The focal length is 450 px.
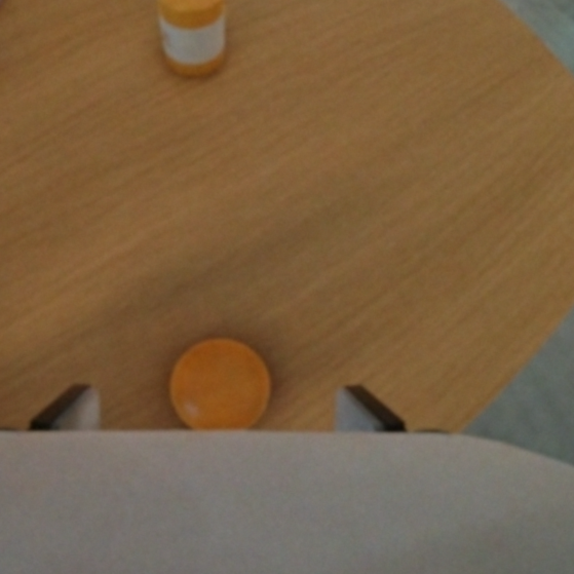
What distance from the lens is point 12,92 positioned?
0.266 meters

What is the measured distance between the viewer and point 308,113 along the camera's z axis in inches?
11.60

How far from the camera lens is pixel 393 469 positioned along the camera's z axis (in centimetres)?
5.4

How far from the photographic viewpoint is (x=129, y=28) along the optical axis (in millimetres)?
291

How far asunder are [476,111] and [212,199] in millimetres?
219

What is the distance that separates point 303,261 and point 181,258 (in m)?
0.073

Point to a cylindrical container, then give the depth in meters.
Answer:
(182, 35), 0.244 meters

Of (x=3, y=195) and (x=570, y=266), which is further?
(x=570, y=266)

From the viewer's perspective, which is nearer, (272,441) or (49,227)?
(272,441)

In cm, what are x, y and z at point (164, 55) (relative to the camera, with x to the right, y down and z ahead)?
(-8.5, -16.7, 28.9)

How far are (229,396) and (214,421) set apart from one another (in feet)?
0.049

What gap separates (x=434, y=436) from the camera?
2.92 inches

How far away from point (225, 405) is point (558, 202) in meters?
0.288

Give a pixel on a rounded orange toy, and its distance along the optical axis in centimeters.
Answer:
[226, 395], 20.3 centimeters

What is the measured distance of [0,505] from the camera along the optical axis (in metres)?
0.035

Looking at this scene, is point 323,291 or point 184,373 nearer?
point 184,373

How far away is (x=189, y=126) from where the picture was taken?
0.280 metres

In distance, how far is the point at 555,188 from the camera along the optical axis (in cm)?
31.5

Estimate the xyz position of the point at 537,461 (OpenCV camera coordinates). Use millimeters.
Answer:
(37, 26, 57)
